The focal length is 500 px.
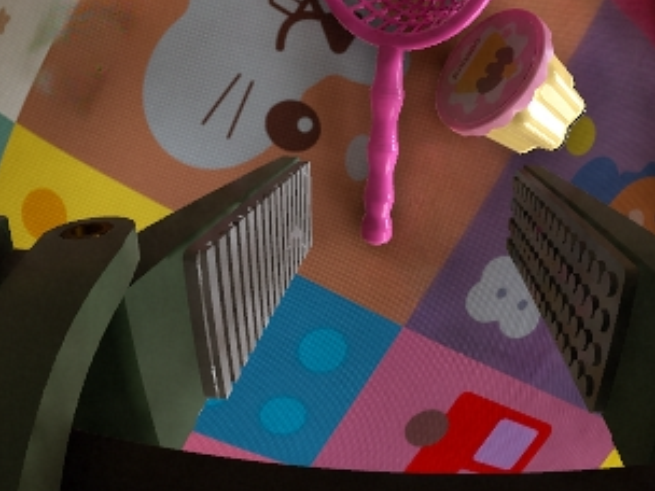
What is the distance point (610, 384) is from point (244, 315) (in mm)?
54

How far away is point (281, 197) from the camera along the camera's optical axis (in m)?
0.095

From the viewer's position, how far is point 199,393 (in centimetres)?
6.4

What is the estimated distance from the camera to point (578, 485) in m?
0.021

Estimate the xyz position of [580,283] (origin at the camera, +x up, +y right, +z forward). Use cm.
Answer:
(-0.6, 3.7, 6.6)

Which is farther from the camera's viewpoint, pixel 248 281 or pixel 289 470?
pixel 248 281

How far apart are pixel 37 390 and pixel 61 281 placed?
0.016 meters

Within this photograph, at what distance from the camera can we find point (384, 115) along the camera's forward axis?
0.183 meters

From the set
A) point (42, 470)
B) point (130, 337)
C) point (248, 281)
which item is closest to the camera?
point (42, 470)

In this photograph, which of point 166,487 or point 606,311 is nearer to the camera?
point 166,487

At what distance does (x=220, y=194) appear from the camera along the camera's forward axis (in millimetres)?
83

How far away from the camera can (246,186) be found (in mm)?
89

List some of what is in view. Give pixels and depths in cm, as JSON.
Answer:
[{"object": "yellow pudding toy", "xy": [513, 76], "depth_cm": 16.2}]

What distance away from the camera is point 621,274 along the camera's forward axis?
5.2 centimetres

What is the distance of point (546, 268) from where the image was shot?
84 mm

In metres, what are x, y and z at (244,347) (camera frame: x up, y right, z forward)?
(-0.015, -0.013, 0.075)

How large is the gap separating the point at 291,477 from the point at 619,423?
49 millimetres
